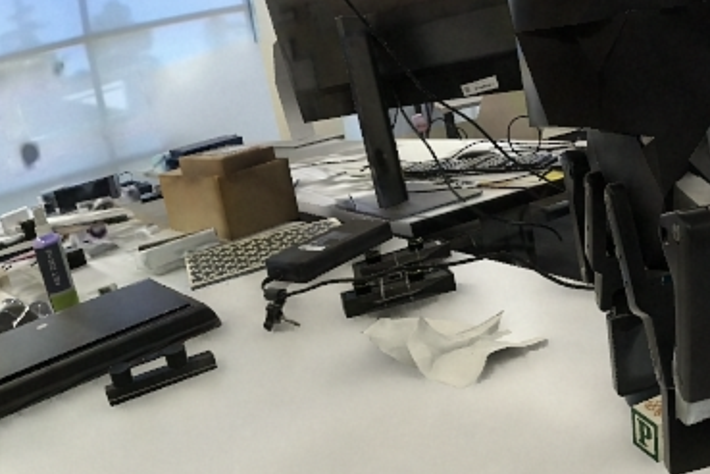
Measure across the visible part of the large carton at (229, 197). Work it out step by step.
Real size ≈ 13.1 cm
Endpoints: (227, 175), (233, 240)
Size in pixels = √((233 − 227)² + (240 − 175)²) = 65 px
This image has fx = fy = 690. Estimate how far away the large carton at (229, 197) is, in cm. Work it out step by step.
Distance = focal length × real size ÷ size in pixels = 690 × 13.1 ÷ 65 = 139.1 cm
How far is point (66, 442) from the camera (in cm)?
57.8
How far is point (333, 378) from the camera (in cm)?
63.4
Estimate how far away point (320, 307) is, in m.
0.840
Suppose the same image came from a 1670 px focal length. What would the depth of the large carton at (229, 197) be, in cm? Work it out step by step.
Distance = focal length × real size ÷ size in pixels = 1670 × 13.1 ÷ 65 = 336.6 cm
